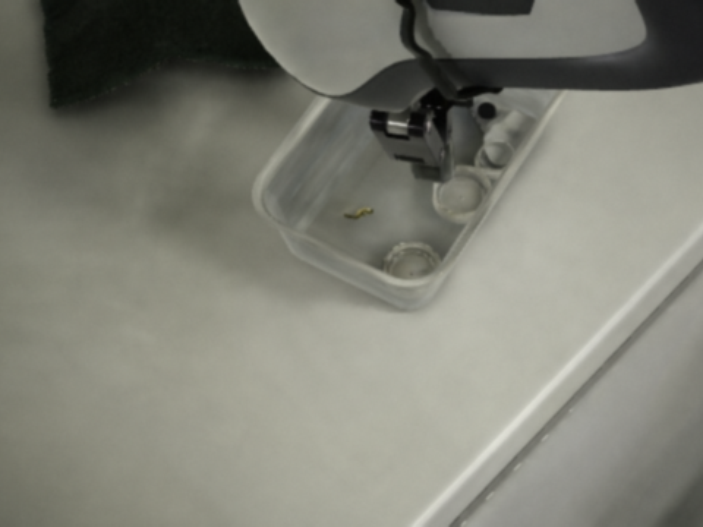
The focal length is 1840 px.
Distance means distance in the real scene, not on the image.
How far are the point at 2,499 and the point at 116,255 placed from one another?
0.493 feet

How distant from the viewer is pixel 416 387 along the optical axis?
0.944 metres

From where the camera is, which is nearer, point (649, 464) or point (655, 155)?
point (655, 155)

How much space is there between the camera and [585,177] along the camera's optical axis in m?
1.004

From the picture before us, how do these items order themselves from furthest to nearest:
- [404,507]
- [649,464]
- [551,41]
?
[649,464] → [404,507] → [551,41]

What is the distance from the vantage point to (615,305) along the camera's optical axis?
3.155 feet

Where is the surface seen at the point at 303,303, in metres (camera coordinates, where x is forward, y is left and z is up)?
(0.973, 0.025, -0.021)

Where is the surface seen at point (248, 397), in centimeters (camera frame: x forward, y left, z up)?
(94.6, 5.3, -6.9)

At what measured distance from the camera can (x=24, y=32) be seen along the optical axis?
3.546 ft

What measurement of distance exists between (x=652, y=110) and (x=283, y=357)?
253 mm

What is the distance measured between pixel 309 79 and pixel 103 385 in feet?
1.153

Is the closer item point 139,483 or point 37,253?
point 139,483

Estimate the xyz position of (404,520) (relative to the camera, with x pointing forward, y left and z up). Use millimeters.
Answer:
(906, -26, -126)

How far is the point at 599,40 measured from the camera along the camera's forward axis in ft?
1.693

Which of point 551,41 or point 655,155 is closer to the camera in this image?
point 551,41

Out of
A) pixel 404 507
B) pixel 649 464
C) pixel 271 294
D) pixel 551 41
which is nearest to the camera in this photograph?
pixel 551 41

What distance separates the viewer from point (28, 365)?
964 millimetres

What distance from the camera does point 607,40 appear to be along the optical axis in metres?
0.514

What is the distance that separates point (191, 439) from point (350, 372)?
89 mm

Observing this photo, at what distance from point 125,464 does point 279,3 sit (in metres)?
0.371

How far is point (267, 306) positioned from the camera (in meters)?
0.974

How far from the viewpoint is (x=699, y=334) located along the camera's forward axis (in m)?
1.116

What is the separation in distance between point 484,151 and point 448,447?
0.176 metres
